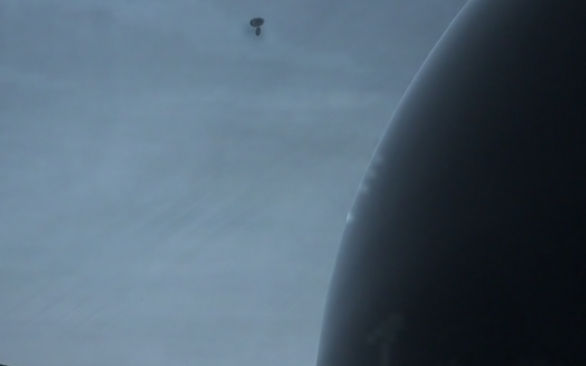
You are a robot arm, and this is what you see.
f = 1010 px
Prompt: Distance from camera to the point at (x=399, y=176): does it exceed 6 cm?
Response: yes

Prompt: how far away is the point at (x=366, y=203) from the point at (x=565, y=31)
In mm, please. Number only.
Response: 28

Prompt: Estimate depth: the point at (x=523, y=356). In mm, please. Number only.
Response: 63

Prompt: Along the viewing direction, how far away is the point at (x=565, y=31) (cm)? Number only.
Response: 7.2

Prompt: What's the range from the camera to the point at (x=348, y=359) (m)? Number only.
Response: 0.087

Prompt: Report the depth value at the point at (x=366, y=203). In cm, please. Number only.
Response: 9.4

